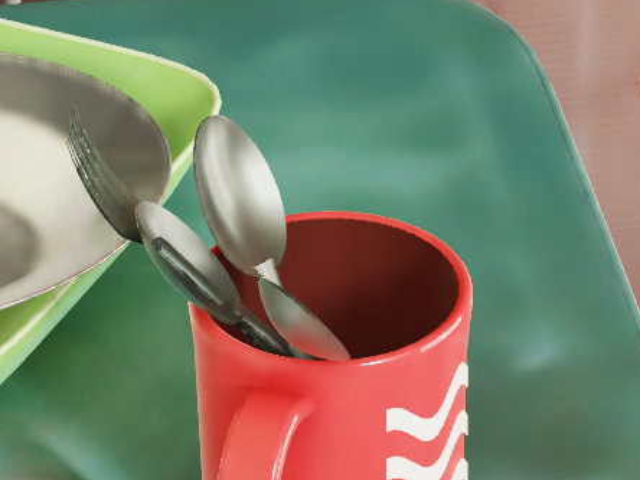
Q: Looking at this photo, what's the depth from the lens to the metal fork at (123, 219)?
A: 1.66 meters
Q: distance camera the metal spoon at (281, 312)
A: 1.62 meters
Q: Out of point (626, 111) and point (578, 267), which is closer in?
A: Point (578, 267)
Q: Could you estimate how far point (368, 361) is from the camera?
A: 1.65 meters
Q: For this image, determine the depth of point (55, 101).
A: 1.89 meters
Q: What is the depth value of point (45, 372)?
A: 1.81 meters
